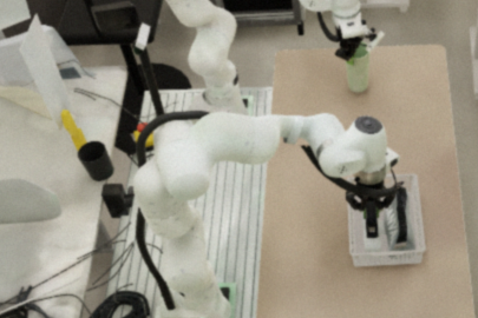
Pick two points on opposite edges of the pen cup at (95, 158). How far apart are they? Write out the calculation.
Actual span ≈ 13.1 cm
Opposite edges: (87, 142), (105, 179)
Apparent span = √((105 − 87)² + (179 − 142)²) = 41 px
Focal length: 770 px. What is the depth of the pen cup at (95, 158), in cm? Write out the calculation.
Distance from the camera = focal length × actual span / apparent span = 770 × 13.1 / 41 = 246.0 cm
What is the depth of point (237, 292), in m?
2.362
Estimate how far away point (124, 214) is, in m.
2.546
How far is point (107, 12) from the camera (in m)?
2.989
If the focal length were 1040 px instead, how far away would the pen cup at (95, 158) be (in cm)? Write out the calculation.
Distance from the camera = focal length × actual span / apparent span = 1040 × 13.1 / 41 = 332.3 cm
